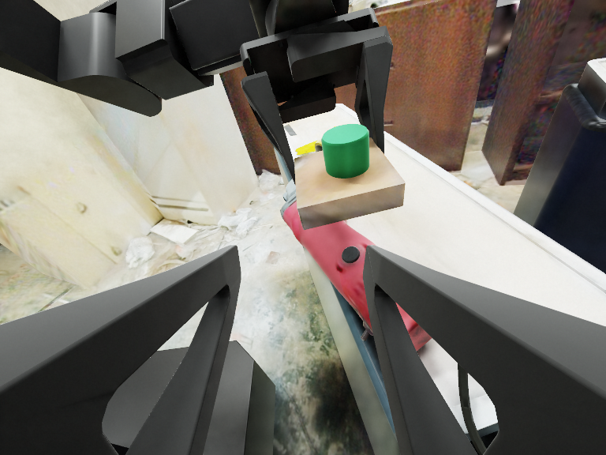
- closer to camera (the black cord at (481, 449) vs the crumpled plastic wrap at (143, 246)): The black cord.
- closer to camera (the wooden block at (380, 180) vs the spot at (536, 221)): The wooden block at (380, 180).
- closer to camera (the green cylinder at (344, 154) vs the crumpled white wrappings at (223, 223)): The green cylinder.
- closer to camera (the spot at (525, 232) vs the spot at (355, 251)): The spot at (355, 251).
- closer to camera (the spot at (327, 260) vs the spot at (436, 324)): The spot at (436, 324).
